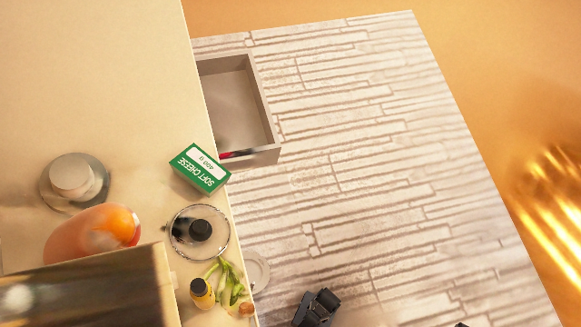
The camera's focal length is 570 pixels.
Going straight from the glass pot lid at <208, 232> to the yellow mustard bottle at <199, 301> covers 0.7 feet.
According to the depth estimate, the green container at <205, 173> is 5.1 feet from the camera.
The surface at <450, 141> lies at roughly 9.1 feet from the camera.
